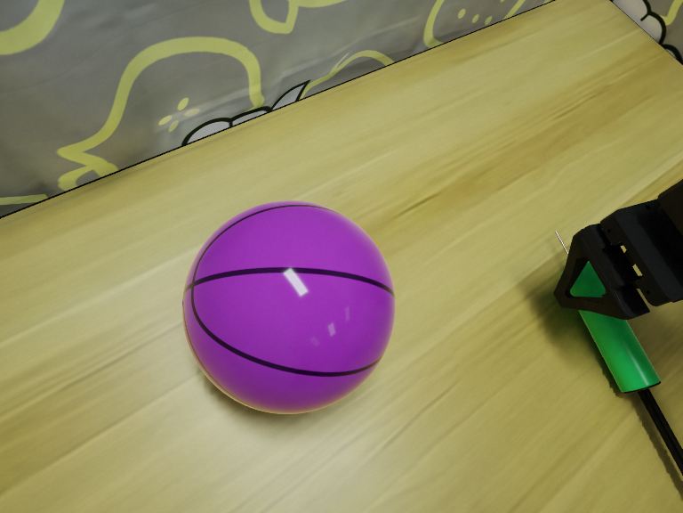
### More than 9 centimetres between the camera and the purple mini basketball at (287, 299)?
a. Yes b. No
a

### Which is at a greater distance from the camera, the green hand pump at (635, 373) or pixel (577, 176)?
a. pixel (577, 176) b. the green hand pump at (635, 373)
a

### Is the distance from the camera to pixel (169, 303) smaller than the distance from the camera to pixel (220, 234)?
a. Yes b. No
b

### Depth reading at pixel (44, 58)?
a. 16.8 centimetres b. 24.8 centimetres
b

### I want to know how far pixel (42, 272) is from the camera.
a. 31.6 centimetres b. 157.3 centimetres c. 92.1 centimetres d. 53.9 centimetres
a

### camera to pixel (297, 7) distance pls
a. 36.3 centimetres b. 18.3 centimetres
a

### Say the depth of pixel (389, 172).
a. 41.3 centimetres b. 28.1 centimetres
a

